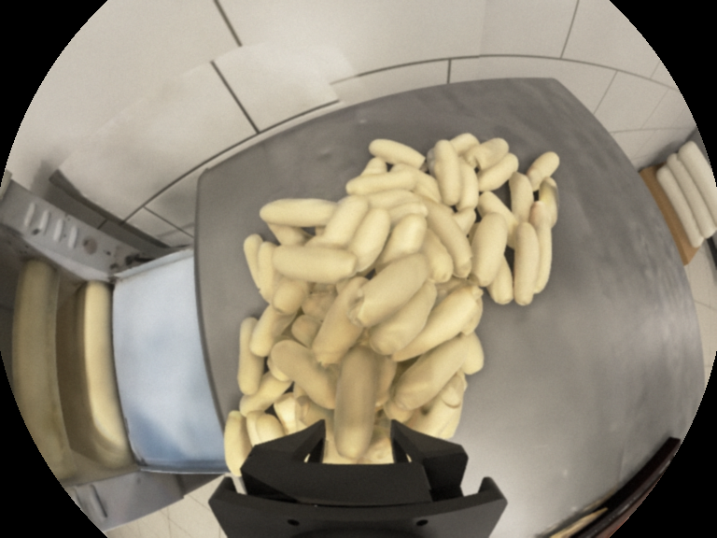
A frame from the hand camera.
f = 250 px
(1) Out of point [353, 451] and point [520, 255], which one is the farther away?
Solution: point [520, 255]
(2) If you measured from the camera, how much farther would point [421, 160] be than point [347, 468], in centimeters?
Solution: 20.6 cm
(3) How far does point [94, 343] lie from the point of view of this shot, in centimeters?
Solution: 25.7 cm
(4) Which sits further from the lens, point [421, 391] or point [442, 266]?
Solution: point [442, 266]
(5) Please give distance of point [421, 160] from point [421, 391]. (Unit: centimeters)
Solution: 25.1 cm
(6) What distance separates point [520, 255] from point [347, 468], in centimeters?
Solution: 23.0 cm
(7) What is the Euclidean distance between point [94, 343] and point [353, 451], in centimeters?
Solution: 47.5 cm
